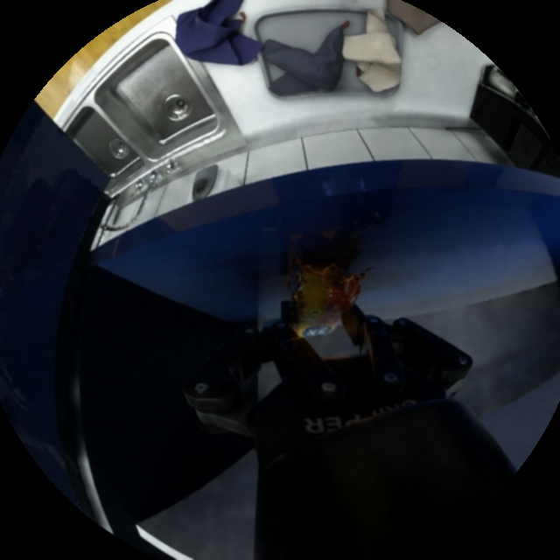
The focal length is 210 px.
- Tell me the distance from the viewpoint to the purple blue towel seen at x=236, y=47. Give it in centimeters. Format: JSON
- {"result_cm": 30.3}
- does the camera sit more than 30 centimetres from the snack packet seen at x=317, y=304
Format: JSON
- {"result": false}
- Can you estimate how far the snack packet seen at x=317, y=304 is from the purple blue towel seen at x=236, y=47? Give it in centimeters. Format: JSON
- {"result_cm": 67.5}
